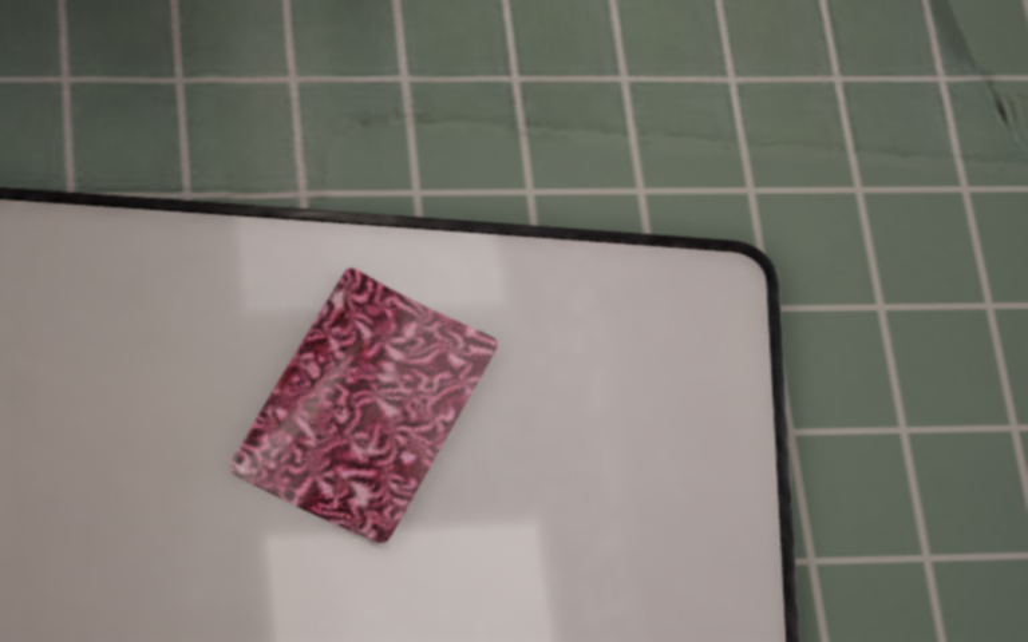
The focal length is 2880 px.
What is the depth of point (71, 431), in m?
0.90
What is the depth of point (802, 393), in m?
0.95
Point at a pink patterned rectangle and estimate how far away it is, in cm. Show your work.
Pixel: (329, 397)
Endpoints: (288, 363), (440, 449)
Span in pixels = √((440 - 288)² + (449 - 363)²) = 175 px
True span ≈ 5.6 cm
Depth = focal length × true span / span in pixels = 2880 × 5.6 / 175 = 92.2 cm
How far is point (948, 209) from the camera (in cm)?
99.6
